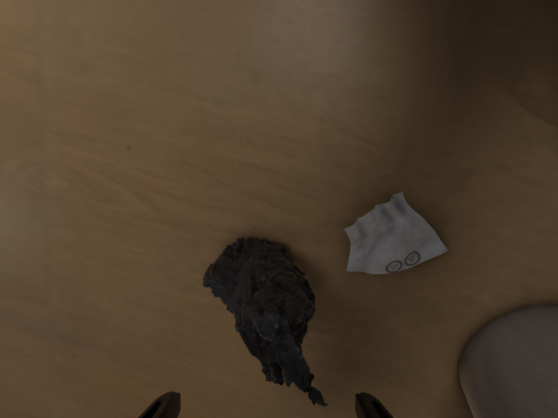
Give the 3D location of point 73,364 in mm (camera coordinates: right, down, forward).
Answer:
(-345, 262, 500)

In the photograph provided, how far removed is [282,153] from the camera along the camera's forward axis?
0.333 metres

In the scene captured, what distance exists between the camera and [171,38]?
0.315 meters

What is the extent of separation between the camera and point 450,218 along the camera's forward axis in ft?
1.066

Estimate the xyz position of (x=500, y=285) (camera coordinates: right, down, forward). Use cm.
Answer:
(24.7, 8.5, 33.8)

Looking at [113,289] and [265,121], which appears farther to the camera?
[113,289]

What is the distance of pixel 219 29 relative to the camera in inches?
12.01

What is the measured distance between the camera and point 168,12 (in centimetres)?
30.8

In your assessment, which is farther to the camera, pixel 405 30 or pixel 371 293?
pixel 371 293

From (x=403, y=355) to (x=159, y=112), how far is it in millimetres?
423

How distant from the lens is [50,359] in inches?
19.92

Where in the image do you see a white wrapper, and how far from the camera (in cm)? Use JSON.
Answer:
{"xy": [388, 245], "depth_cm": 30.7}

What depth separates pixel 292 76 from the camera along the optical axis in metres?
0.307

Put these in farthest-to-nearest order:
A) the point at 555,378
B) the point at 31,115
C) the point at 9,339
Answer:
the point at 9,339 > the point at 31,115 > the point at 555,378

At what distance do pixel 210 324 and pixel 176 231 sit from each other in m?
0.144

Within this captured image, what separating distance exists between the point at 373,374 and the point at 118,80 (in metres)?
0.484

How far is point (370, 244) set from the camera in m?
0.309

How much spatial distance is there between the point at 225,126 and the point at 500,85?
271 millimetres
